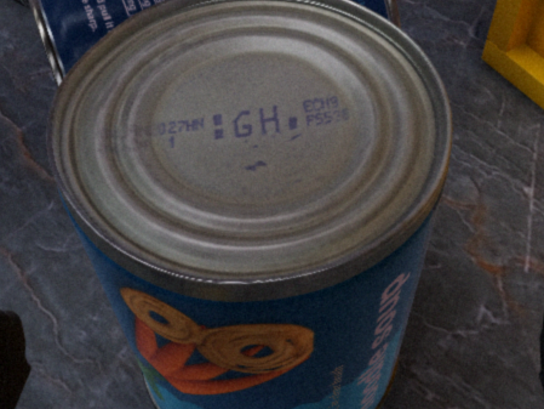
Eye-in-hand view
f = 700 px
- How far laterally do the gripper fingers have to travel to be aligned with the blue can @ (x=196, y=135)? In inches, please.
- left: 0.7 inches
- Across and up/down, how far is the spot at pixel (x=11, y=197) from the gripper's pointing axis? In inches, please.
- left: 4.3 inches, down: 2.7 inches
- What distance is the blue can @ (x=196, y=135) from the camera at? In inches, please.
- 5.8 inches
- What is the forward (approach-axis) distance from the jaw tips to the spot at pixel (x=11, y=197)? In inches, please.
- 5.6 inches
